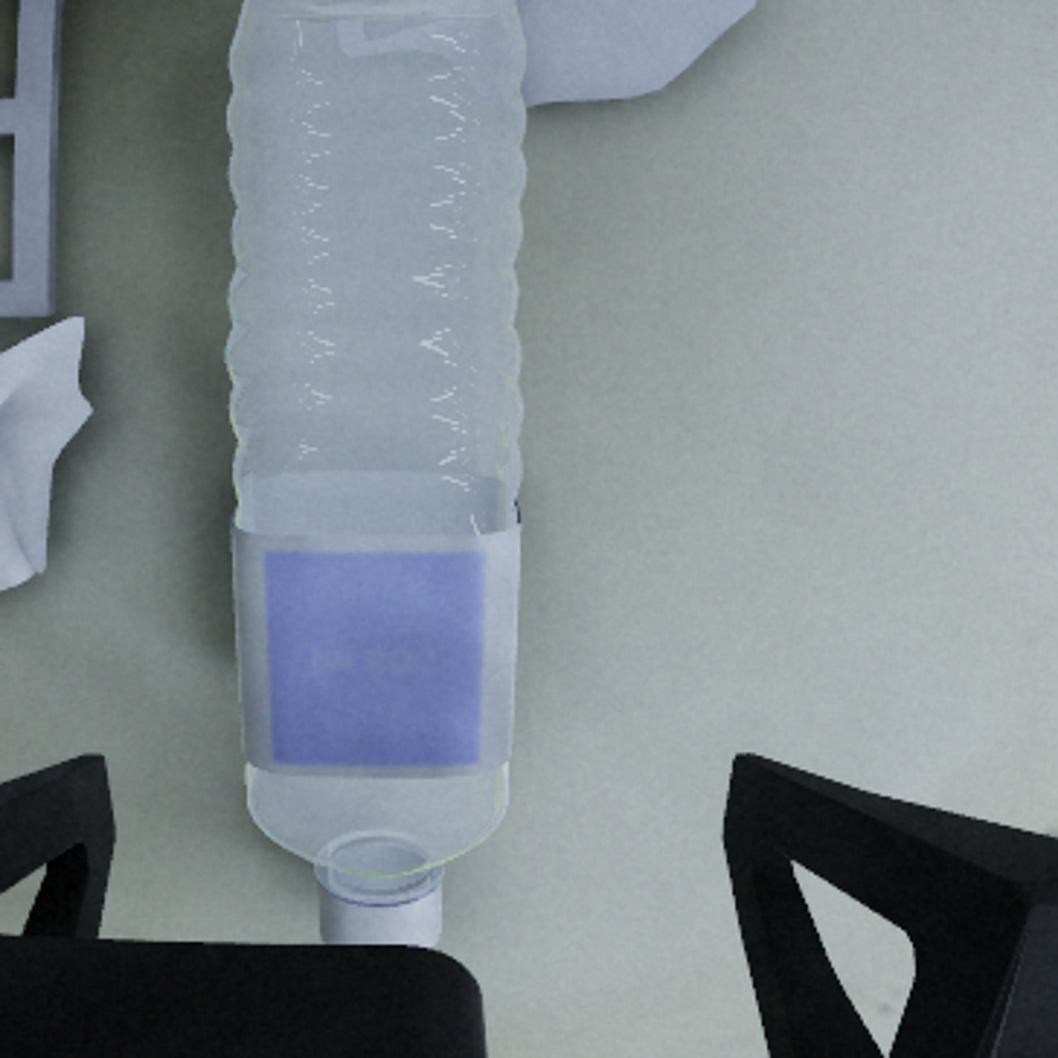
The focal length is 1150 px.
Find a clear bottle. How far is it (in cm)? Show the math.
Pixel: (408, 728)
Opposite edges: (238, 435), (516, 435)
Span in pixels = 516 - 238 = 278 px
Real span ≈ 4.8 cm
Depth = focal length * real span / span in pixels = 1150 * 4.8 / 278 = 19.9 cm
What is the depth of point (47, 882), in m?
0.15
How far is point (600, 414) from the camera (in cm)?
23.8
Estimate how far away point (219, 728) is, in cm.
26.6
